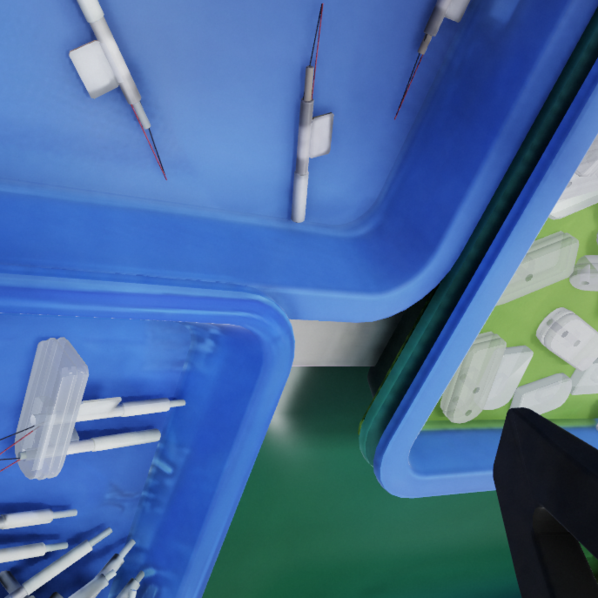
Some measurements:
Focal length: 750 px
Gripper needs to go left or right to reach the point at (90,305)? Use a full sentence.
In the photo, the point at (90,305) is found to the left of the gripper.
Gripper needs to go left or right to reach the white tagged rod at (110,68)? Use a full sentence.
In the photo, the white tagged rod at (110,68) is found to the left of the gripper.
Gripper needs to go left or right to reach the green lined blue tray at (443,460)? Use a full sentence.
In the photo, the green lined blue tray at (443,460) is found to the right of the gripper.
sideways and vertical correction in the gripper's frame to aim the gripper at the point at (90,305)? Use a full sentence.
Move the gripper 38 mm to the left and 40 mm down.
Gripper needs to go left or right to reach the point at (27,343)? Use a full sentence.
In the photo, the point at (27,343) is found to the left of the gripper.
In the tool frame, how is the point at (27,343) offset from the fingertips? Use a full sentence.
Move 65 mm to the left, 66 mm down and 118 mm forward.
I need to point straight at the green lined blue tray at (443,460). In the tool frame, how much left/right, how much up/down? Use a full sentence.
Move the gripper 104 mm to the right and 176 mm down.
